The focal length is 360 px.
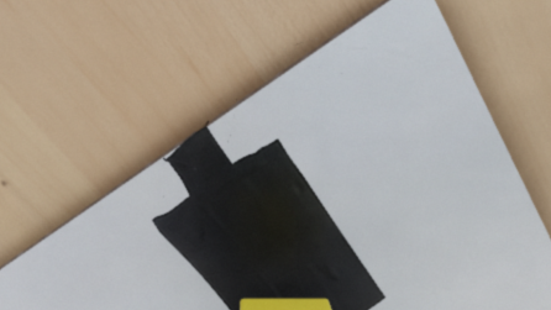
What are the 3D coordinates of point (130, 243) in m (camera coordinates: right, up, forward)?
(-0.052, -0.032, 0.125)

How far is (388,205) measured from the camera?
4.82 inches

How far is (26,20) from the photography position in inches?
4.10

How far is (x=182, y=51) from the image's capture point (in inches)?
4.29

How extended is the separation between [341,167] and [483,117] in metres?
0.043

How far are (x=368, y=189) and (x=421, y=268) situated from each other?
37 mm

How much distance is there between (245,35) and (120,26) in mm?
37

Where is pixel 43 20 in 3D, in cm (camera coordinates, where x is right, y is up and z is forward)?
(-7.0, 4.0, 10.4)

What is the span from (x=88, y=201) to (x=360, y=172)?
95 millimetres

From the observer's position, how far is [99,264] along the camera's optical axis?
0.420 feet

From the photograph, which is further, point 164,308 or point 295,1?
point 164,308

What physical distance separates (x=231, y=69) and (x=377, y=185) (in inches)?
2.32

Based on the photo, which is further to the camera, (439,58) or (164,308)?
(164,308)

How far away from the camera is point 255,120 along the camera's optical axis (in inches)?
4.36

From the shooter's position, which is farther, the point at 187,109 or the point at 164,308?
the point at 164,308

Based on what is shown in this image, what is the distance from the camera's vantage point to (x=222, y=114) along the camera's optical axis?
112 millimetres

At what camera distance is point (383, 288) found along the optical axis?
13.4 centimetres

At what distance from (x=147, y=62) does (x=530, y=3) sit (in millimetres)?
110

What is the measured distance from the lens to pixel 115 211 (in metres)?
0.120

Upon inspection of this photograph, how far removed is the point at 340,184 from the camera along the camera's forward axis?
119 mm

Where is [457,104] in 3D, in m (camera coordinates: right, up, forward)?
(0.052, 0.015, 0.111)
